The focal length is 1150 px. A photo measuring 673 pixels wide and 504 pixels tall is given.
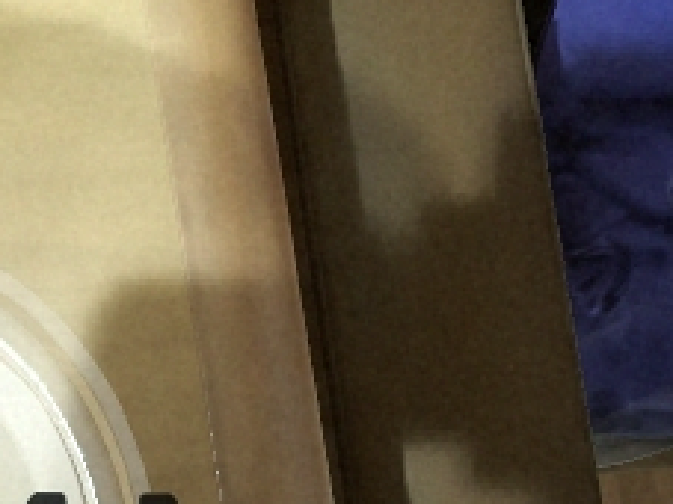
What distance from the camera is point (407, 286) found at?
1.137 feet

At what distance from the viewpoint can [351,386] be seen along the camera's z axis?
13.58 inches

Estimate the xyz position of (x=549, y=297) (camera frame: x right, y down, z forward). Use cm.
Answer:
(6.1, 1.3, 35.2)

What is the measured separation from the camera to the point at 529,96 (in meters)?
0.356

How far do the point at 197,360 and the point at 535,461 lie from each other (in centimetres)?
12.8

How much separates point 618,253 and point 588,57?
0.236 ft

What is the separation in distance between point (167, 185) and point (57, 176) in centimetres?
2.6

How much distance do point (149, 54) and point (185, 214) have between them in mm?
39

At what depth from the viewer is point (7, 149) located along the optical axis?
0.261m

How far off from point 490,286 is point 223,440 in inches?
4.56

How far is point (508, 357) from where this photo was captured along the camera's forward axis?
34.8 cm

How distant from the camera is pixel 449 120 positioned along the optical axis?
0.350m

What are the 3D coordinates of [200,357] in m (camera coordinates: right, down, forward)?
(-0.032, 0.024, 0.263)

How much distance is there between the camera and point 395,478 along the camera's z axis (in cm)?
34.4

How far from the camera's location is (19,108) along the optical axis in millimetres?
262

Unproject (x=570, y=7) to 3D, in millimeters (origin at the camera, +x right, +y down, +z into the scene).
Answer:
(83, -89, 436)

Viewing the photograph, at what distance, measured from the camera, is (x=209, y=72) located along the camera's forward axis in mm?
268
